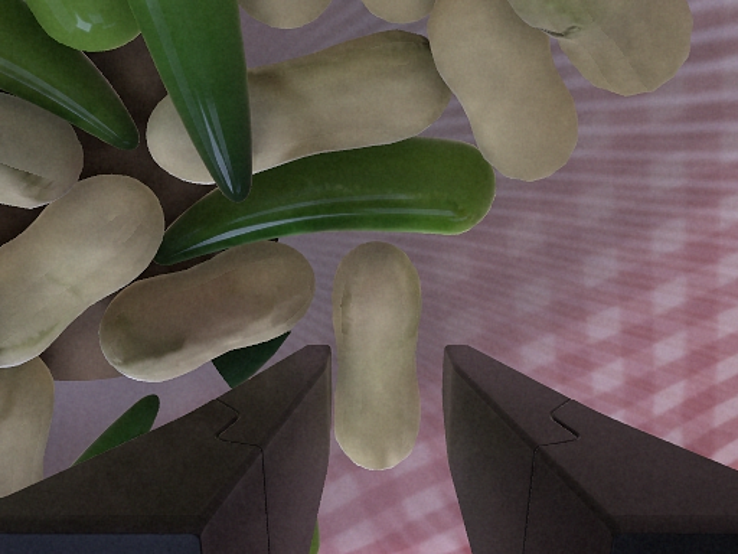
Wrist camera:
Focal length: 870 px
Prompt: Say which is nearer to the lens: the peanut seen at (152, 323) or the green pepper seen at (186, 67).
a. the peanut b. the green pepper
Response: b

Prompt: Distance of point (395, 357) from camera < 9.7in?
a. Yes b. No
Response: a

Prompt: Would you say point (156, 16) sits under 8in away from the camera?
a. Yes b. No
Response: a

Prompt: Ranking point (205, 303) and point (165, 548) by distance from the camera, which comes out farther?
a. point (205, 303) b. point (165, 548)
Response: a

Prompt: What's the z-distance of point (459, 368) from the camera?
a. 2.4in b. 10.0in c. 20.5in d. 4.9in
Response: d

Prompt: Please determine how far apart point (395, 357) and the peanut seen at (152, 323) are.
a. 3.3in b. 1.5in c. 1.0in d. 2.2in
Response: b

